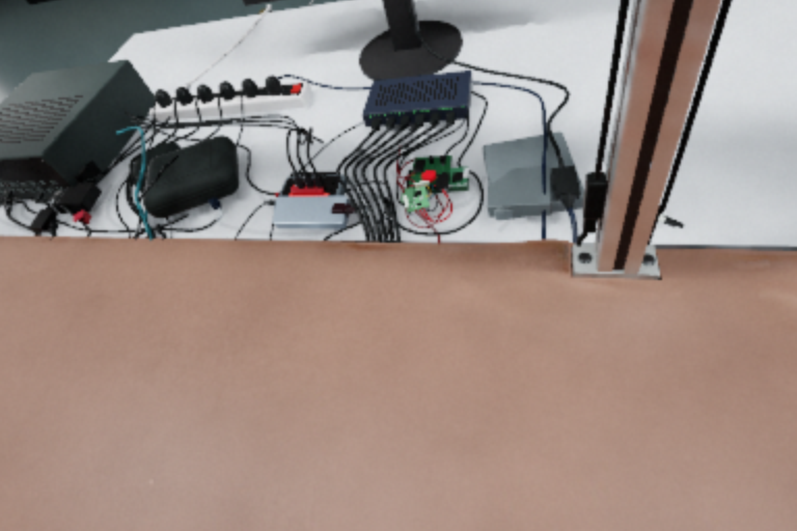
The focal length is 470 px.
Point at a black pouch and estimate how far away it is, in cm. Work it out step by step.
Position in the image: (216, 171)
Endpoints: (145, 193), (238, 160)
Size in the image = sqrt((238 - 145)^2 + (193 - 160)^2) = 99 px
Real size: about 14.7 cm
Distance from the camera = focal length * real size / size in the image = 470 * 14.7 / 99 = 69.8 cm
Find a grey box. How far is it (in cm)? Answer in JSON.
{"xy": [521, 193], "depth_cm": 56.9}
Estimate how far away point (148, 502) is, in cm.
46.3
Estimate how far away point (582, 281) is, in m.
0.492
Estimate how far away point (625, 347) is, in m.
0.445
